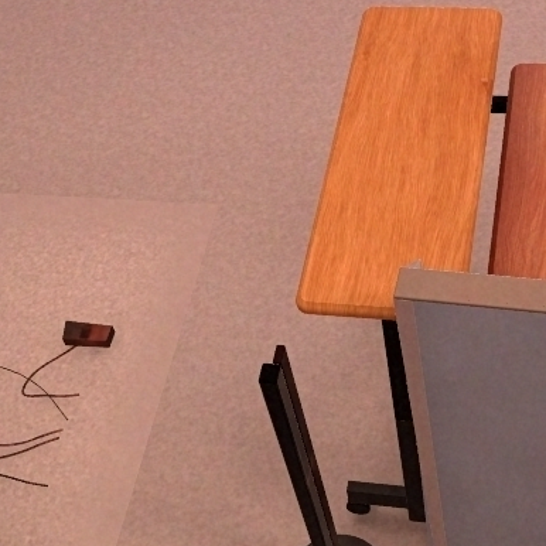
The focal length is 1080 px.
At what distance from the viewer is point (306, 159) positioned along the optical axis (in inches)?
104.89

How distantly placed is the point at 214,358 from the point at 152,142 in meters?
0.70

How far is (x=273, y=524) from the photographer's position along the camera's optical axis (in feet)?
6.79

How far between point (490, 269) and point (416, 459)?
370mm

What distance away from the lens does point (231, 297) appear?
243.6 centimetres

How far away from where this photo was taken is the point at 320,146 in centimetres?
268.3

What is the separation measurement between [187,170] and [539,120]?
1151 mm

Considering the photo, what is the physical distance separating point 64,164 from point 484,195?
105.7 centimetres

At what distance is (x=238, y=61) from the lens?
292.5 cm

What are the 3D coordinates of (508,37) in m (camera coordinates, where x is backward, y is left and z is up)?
(-2.817, -0.609, 0.606)

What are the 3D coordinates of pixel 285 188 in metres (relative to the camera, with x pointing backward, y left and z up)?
(-2.615, -0.030, 0.200)

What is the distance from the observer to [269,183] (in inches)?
103.72

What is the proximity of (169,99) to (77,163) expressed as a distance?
0.30 m

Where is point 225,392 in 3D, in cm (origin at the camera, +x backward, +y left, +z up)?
(-228.0, 10.0, -25.3)

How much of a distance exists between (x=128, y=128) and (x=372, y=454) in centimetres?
116.3

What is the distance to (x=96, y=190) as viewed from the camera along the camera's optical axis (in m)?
2.71

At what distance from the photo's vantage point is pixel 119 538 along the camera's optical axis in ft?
6.92

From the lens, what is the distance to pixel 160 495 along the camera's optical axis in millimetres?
2152
